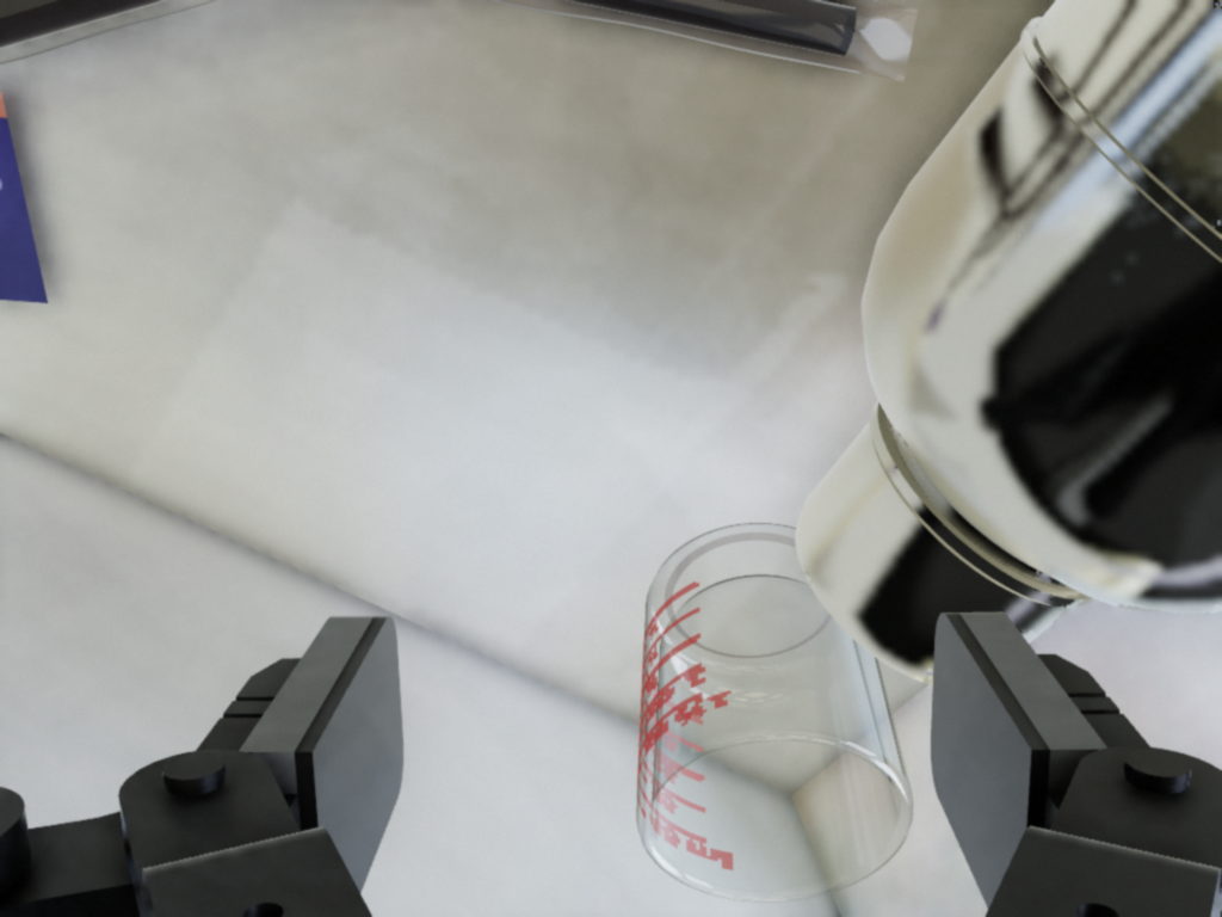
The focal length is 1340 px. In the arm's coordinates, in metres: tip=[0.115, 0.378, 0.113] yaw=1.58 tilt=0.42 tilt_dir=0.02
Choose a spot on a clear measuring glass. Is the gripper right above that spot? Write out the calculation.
Clear measuring glass: pixel (782, 742)
Spot straight below the gripper: (655, 316)
Error right in the picture: about 0.023 m
Error up in the picture: about -0.080 m
Picture right, in the arm's axes = (cos(yaw), sin(yaw)) = (cos(1.58), sin(1.58)) = (-0.009, 1.000)
Picture up, in the arm's axes = (-sin(yaw), cos(yaw)) = (-1.000, -0.009)
Move = error right * picture right + error up * picture up = 0.023 * (-0.009, 1.000) + (-0.080) * (-1.000, -0.009) = (0.080, 0.024) m
New position = tip + move = (0.115, 0.378) + (0.080, 0.024) = (0.195, 0.402) m
Distance to move = sqrt(0.080^2 + 0.024^2) = 0.084 m
Lined up (within 0.02 m)? 0.084 >= 0.02, so no
